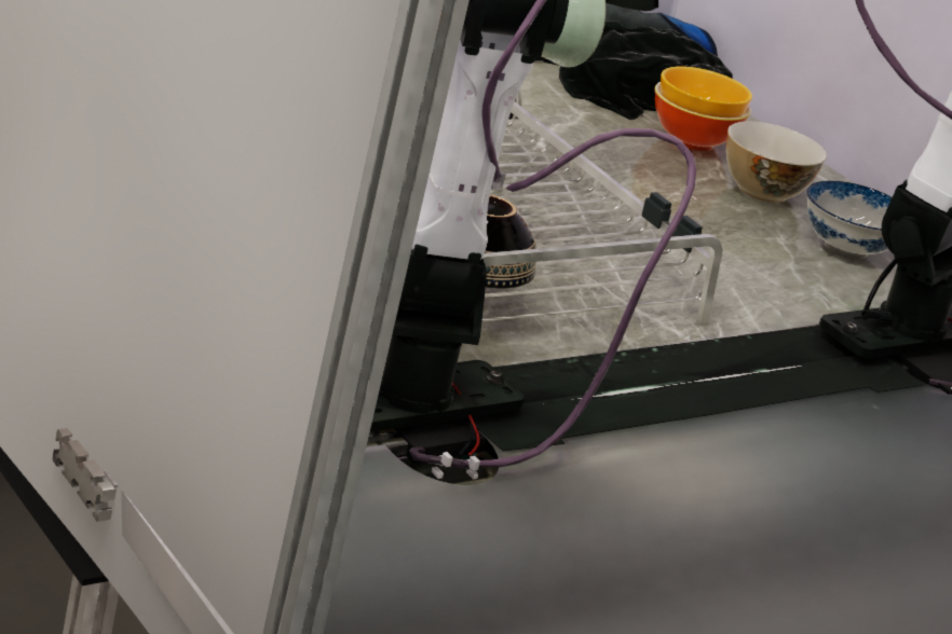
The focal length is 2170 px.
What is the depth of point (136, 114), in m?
1.632
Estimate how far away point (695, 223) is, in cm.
215.9
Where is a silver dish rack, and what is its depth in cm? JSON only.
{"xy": [655, 216], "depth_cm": 219.9}
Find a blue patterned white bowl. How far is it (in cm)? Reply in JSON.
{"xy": [858, 216], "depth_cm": 243.8}
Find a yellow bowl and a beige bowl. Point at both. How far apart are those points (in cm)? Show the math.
Yellow bowl: pixel (679, 80), depth ≈ 263.5 cm
Beige bowl: pixel (775, 161), depth ≈ 244.0 cm
Difference across the image ≈ 12.6 cm
Depth difference = 263.5 - 244.0 = 19.5 cm
Distance = sqrt(difference across the image^2 + depth difference^2) = sqrt(12.6^2 + 19.5^2) = 23.2 cm
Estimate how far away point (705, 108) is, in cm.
254.5
